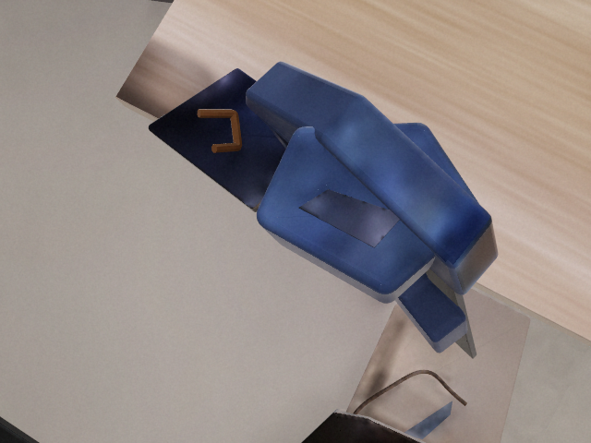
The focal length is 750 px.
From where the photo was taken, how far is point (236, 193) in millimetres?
267

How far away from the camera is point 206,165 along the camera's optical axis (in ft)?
0.888

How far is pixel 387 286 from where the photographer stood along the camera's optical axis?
0.640 feet

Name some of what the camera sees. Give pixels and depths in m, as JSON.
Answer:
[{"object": "blue clamp", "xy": [350, 154], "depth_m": 0.199}]

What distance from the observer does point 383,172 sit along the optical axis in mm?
198

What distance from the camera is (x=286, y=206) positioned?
0.201 m

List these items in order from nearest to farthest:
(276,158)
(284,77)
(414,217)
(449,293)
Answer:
(414,217)
(284,77)
(276,158)
(449,293)

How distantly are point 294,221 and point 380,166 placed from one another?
27 millimetres

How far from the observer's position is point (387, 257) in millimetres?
196

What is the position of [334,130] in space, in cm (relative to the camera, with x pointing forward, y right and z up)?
(20.0, 1.1, 2.4)

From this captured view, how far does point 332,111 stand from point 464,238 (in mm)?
49

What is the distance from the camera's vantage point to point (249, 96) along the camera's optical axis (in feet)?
0.775

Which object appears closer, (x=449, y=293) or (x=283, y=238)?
(x=283, y=238)

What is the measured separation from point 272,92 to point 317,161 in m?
0.036

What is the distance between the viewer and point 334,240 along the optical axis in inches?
7.81

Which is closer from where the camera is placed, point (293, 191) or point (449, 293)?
point (293, 191)

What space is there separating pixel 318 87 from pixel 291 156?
0.083 feet

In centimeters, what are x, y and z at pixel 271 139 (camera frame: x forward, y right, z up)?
(26.9, -0.8, 2.9)
